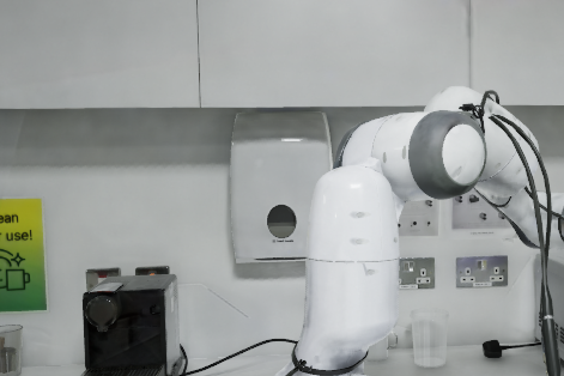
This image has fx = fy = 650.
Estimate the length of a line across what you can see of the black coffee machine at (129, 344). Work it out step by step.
Actual span ≈ 23.2 cm
Endpoints: (83, 346), (179, 342)
Apparent span = sqrt((179 - 83)^2 + (346 - 342)^2) = 96 px
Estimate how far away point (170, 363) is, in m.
1.49
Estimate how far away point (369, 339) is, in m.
0.73
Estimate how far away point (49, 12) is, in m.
1.36
